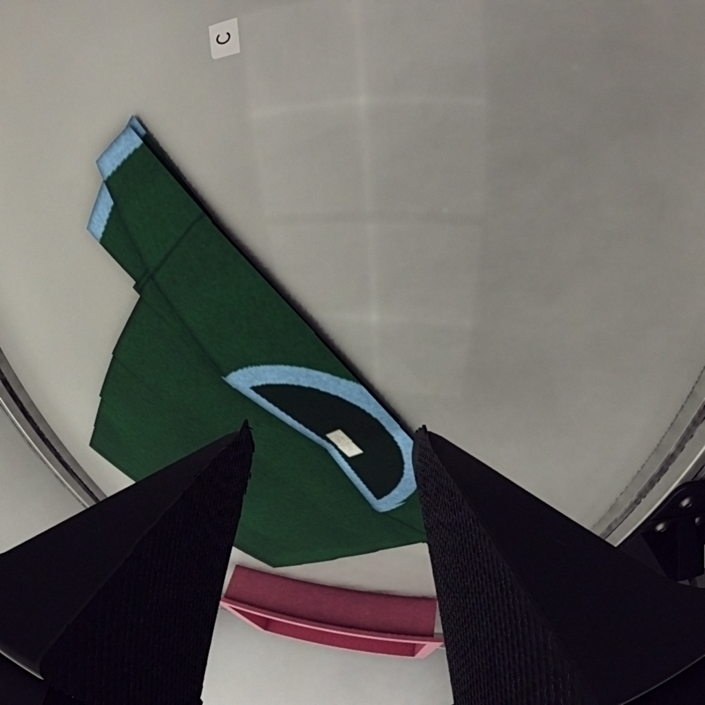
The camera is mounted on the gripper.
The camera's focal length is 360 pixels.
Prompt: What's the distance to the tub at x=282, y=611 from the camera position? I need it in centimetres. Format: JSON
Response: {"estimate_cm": 45.1}

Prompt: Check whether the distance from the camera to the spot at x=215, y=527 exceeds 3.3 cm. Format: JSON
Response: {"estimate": true}

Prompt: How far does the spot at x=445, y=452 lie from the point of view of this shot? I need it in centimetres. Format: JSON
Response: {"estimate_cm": 7.4}

